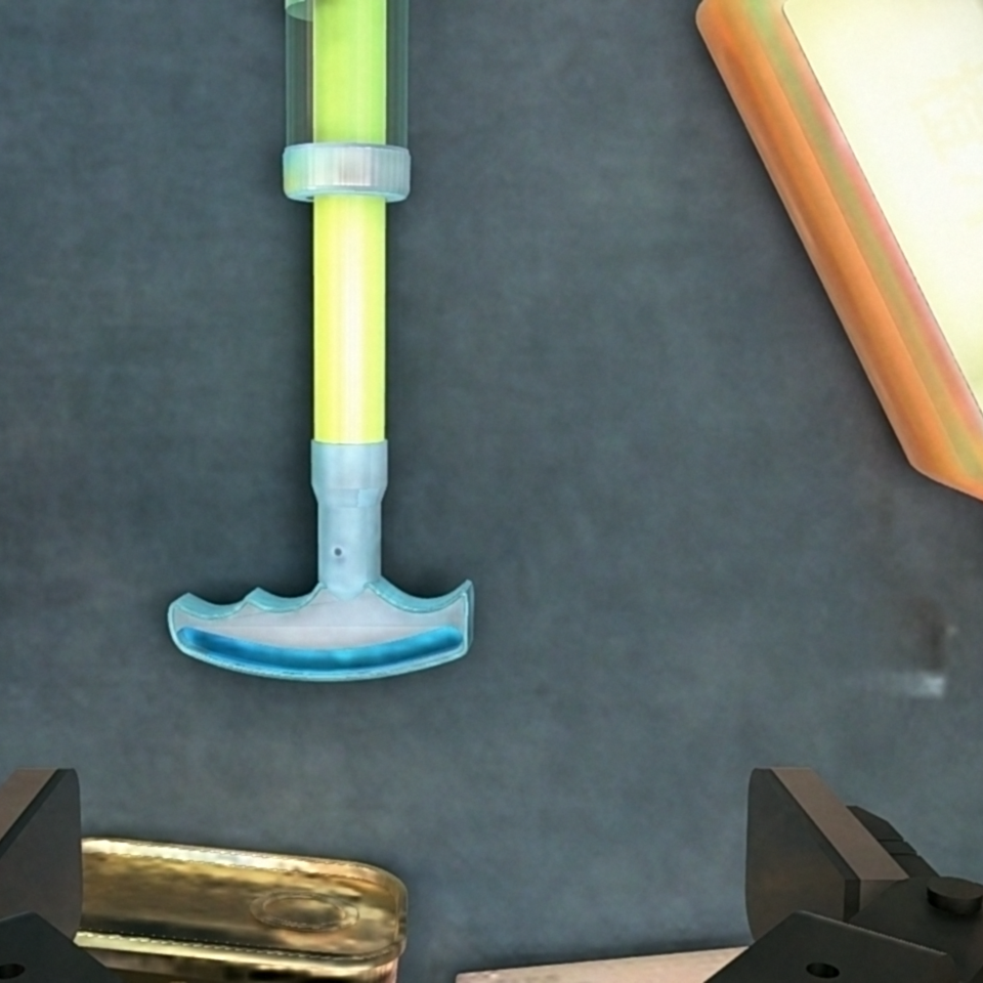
(1) sideways + vertical offset from gripper axis to the surface at column 717, row 852
Answer in a sentence.
Solution: The alignment correction needed for the surface at column 717, row 852 in the gripper's own frame is 0.080 m to the right and 0.073 m down.
(2) How far apart are the jaw tips and the surface at column 959, row 85? Answer in a sentence.
Solution: The straight-line distance between the gripper tips and the surface at column 959, row 85 is 0.207 m.
(3) find the forward offset of the surface at column 717, row 852 from the fingertips along the tool axis
Answer in a sentence.
Solution: Along the tool axis, the surface at column 717, row 852 sits beyond the tool tip by 0.167 m.
